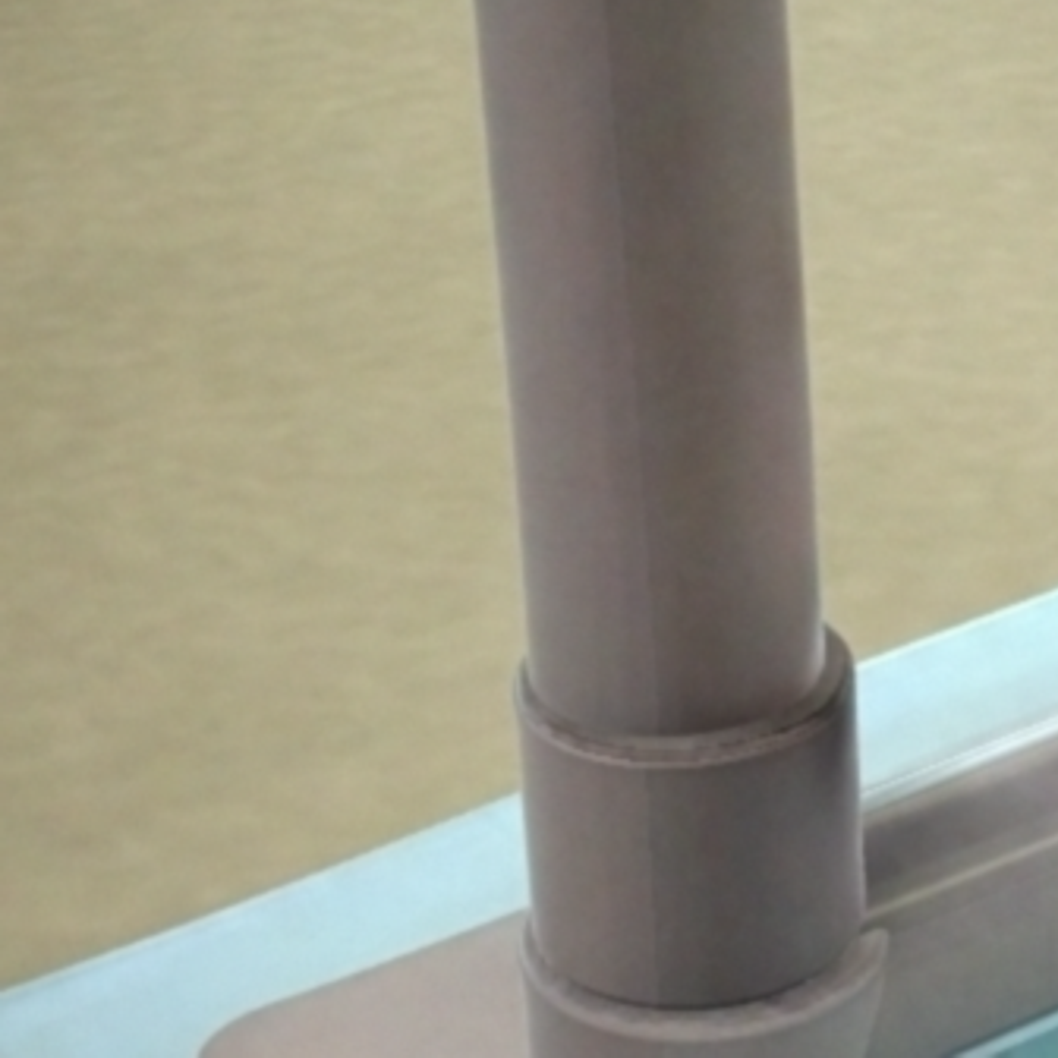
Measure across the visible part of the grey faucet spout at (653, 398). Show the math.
True span ≈ 2.0 cm
Edge pixels: (507, 410), (808, 387)
Span in the image = √((808 - 507)² + (410 - 387)²) = 302 px
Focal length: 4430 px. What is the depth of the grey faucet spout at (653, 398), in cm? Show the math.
Distance = focal length × true span / span in the image = 4430 × 2.0 / 302 = 29.3 cm
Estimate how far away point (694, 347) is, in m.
0.28
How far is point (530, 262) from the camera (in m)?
0.28
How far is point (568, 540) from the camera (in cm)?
29.2
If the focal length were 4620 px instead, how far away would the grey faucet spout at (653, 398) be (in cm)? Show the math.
Distance = focal length × true span / span in the image = 4620 × 2.0 / 302 = 30.6 cm
